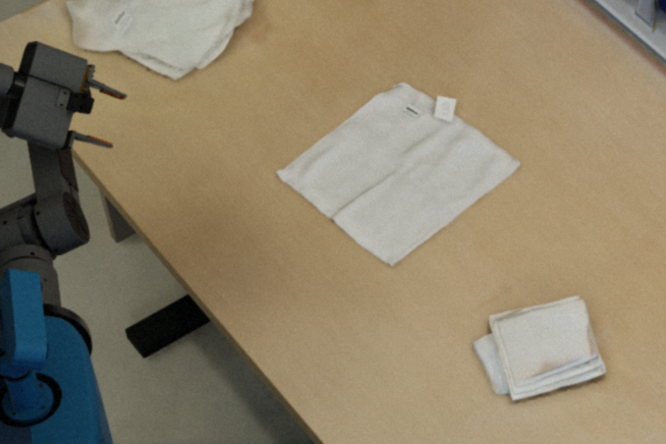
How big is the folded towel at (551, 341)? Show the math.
Actual size ≈ 13.8 cm
Endpoints: (506, 355), (592, 330)
Apparent size = √((592 - 506)² + (355 - 330)²) = 90 px
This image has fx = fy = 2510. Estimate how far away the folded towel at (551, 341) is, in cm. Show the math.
Distance = focal length × actual size / apparent size = 2510 × 13.8 / 90 = 384.9 cm
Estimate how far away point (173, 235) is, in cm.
418.4
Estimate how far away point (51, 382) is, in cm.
335.3
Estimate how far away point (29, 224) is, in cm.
363.8
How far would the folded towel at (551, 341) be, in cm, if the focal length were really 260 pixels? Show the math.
Distance = focal length × actual size / apparent size = 260 × 13.8 / 90 = 39.9 cm
